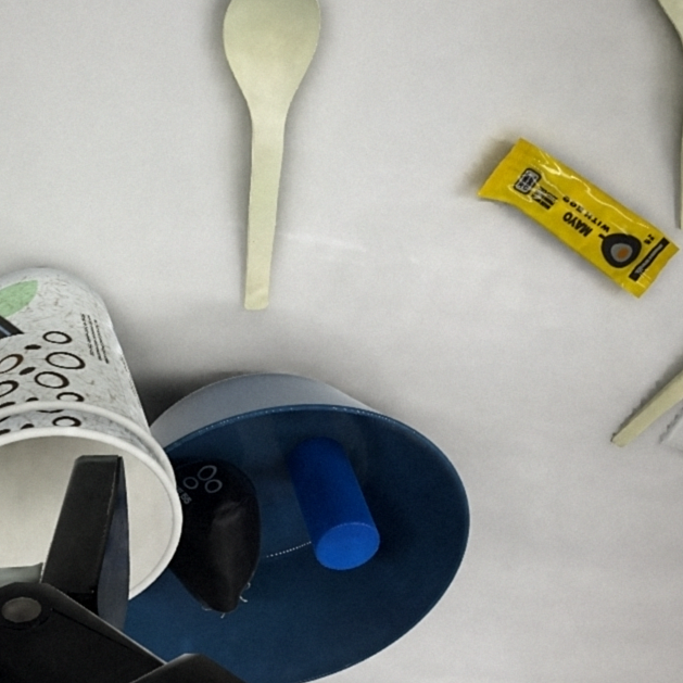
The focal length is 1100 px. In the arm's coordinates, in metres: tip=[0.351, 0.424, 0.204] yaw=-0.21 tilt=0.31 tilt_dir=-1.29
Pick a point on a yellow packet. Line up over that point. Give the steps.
Yellow packet: pixel (530, 174)
Spot straight below the gripper: above the image
Error right in the image: about 0.148 m
Error up in the image: about -0.091 m
Image right, in the arm's axes = (cos(yaw), sin(yaw)) = (cos(-0.21), sin(-0.21)) = (0.978, -0.208)
Image up, in the arm's axes = (-sin(yaw), cos(yaw)) = (0.208, 0.978)
Move = error right * image right + error up * image up = 0.148 * (0.978, -0.208) + (-0.091) * (0.208, 0.978) = (0.126, -0.120) m
Target = tip + move = (0.351, 0.424) + (0.126, -0.120) = (0.477, 0.304) m
Distance to move = sqrt(0.126^2 + (-0.120)^2) = 0.174 m
Already lined up (within 0.02 m)? 0.174 >= 0.02, so no
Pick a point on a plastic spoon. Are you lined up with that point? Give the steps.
Plastic spoon: pixel (274, 35)
Spot straight below the gripper: above the image
Error right in the image: about 0.039 m
Error up in the image: about -0.028 m
Image right, in the arm's axes = (cos(yaw), sin(yaw)) = (cos(-0.21), sin(-0.21)) = (0.978, -0.208)
Image up, in the arm's axes = (-sin(yaw), cos(yaw)) = (0.208, 0.978)
Move = error right * image right + error up * image up = 0.039 * (0.978, -0.208) + (-0.028) * (0.208, 0.978) = (0.032, -0.035) m
Target = tip + move = (0.351, 0.424) + (0.032, -0.035) = (0.383, 0.389) m
Distance to move = sqrt(0.032^2 + (-0.035)^2) = 0.047 m
Lined up (within 0.02 m)? 0.047 >= 0.02, so no
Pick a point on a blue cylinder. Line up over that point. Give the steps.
Blue cylinder: pixel (328, 470)
Spot straight below the gripper: above the image
Error right in the image: about 0.063 m
Error up in the image: about -0.221 m
Image right, in the arm's axes = (cos(yaw), sin(yaw)) = (cos(-0.21), sin(-0.21)) = (0.978, -0.208)
Image up, in the arm's axes = (-sin(yaw), cos(yaw)) = (0.208, 0.978)
Move = error right * image right + error up * image up = 0.063 * (0.978, -0.208) + (-0.221) * (0.208, 0.978) = (0.016, -0.229) m
Target = tip + move = (0.351, 0.424) + (0.016, -0.229) = (0.367, 0.195) m
Distance to move = sqrt(0.016^2 + (-0.229)^2) = 0.230 m
Already lined up (within 0.02 m)? 0.230 >= 0.02, so no
